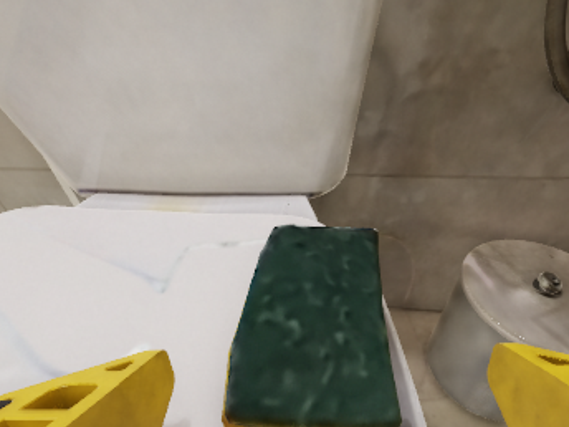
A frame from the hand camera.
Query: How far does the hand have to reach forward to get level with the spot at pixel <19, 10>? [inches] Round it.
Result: 7 inches
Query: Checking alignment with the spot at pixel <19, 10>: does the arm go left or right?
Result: left
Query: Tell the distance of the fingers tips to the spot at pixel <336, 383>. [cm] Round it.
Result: 4 centimetres
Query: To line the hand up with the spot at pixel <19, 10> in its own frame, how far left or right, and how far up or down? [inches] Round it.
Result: 8 inches to the left, then 5 inches up
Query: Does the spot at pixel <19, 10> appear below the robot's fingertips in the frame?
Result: no
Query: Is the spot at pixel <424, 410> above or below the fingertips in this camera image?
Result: below
